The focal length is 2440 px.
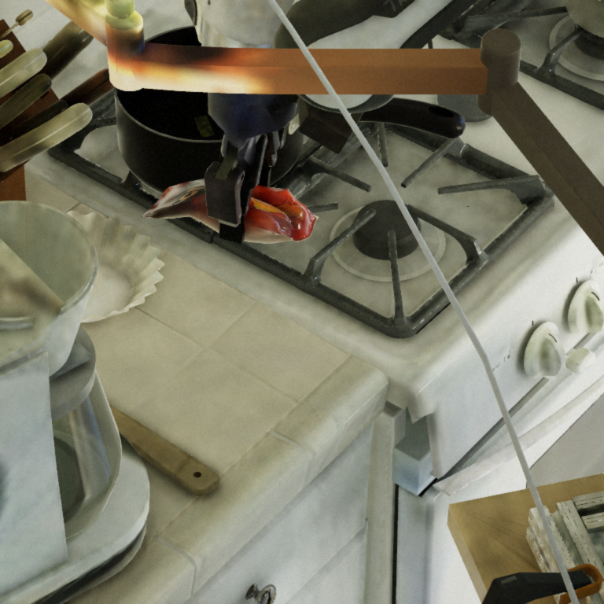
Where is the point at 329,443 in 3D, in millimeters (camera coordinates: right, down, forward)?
(24, 127, 2190)

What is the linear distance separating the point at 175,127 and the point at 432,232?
279 mm

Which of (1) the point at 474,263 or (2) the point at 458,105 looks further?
(2) the point at 458,105

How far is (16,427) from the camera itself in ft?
6.177

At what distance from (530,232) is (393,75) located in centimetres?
81.6

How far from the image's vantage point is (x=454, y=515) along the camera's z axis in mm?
2081

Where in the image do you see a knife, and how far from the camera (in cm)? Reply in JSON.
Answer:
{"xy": [37, 63], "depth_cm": 209.0}

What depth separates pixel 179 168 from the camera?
2.342 meters

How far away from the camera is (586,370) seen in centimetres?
250.7

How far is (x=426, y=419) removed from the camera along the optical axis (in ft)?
7.424

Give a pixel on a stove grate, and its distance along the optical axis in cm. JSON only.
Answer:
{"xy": [538, 197], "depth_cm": 241.1}

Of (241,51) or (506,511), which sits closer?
(241,51)

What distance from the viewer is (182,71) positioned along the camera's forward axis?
1.619 metres

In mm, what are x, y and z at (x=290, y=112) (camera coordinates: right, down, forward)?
(-9, -155, 1992)

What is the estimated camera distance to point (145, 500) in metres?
2.055

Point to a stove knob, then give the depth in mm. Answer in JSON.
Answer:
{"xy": [546, 361], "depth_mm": 2361}

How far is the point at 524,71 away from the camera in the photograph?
101.03 inches

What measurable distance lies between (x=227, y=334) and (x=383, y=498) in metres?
0.239

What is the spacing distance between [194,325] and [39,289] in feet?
1.416

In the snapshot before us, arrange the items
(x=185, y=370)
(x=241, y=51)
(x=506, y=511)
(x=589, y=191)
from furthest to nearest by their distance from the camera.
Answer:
(x=185, y=370) > (x=506, y=511) > (x=241, y=51) > (x=589, y=191)
